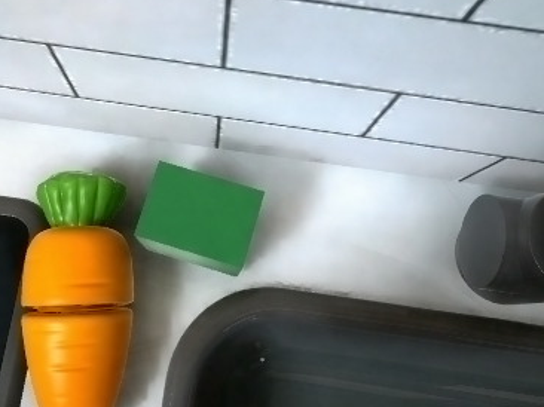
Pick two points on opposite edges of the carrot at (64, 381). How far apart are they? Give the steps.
Actual size ≈ 2.8 cm
Endpoints: (31, 383), (121, 379)
Apparent size = √((121 - 31)² + (383 - 379)²) = 90 px
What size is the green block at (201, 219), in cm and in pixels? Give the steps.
Actual size ≈ 3.6 cm
Endpoints: (144, 202), (252, 234)
Apparent size = √((252 - 144)² + (234 - 202)²) = 113 px
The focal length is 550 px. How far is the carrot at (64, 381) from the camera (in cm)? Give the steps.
Depth = focal length × actual size / apparent size = 550 × 2.8 / 90 = 17.1 cm
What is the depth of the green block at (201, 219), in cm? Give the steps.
Depth = focal length × actual size / apparent size = 550 × 3.6 / 113 = 17.5 cm
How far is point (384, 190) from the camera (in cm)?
21.8
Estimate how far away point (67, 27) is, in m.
0.141
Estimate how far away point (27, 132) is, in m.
0.223
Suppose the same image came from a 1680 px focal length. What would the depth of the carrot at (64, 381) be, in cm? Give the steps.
Depth = focal length × actual size / apparent size = 1680 × 2.8 / 90 = 52.3 cm
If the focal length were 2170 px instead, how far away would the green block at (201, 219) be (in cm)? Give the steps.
Depth = focal length × actual size / apparent size = 2170 × 3.6 / 113 = 69.1 cm
